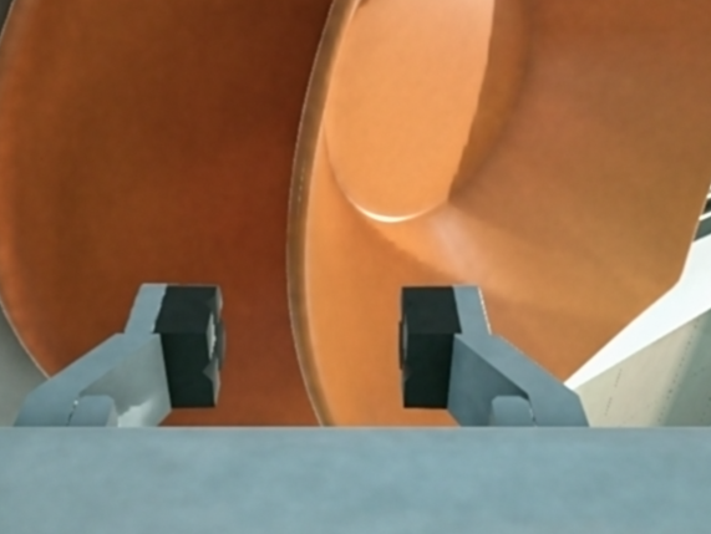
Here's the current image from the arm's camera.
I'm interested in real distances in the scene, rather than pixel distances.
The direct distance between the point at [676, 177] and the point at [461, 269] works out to 0.084 meters.
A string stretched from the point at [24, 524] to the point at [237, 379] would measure 0.148 meters.
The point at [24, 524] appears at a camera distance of 0.098 meters.
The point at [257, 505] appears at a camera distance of 0.101 meters.
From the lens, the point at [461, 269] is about 0.273 meters away.
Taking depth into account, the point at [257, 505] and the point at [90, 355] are 0.050 meters apart.
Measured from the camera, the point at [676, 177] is 0.289 meters away.
